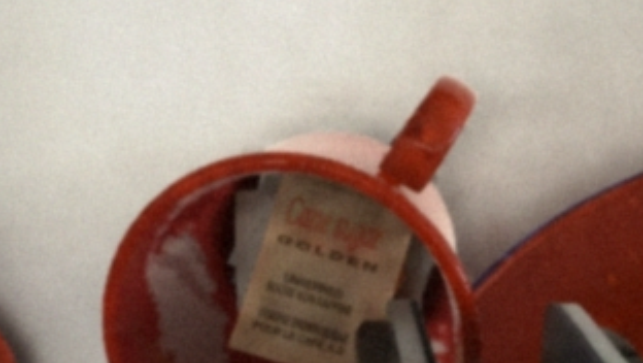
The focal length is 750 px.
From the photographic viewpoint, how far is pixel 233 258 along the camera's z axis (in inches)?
9.76

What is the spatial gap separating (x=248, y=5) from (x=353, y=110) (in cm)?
4.7

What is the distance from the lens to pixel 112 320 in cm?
17.9

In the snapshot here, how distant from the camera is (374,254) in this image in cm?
21.7

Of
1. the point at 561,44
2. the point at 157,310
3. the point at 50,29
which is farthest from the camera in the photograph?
the point at 50,29

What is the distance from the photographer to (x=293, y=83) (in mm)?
242

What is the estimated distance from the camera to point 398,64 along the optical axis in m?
0.236

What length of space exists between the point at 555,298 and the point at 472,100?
7.5 cm

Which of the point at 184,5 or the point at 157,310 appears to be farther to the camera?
the point at 184,5

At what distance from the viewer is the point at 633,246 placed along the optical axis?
0.710 ft

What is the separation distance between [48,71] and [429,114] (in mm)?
143

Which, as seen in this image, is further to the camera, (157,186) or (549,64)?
(157,186)

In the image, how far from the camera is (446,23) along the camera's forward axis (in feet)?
0.757

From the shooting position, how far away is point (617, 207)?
212 mm

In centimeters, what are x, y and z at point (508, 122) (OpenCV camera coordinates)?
(5.8, -1.8, 23.3)

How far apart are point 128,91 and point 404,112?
0.305ft

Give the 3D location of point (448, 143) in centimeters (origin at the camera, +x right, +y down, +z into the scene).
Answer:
(3.0, -0.9, 17.8)

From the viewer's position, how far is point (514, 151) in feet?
0.770

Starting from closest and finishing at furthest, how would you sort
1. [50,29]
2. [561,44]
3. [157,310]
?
[157,310] < [561,44] < [50,29]

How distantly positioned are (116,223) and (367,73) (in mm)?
103

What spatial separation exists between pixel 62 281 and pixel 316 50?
4.93 inches

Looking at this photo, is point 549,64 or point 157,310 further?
point 549,64

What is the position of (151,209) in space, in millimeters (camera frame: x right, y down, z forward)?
(-39, 6, 172)
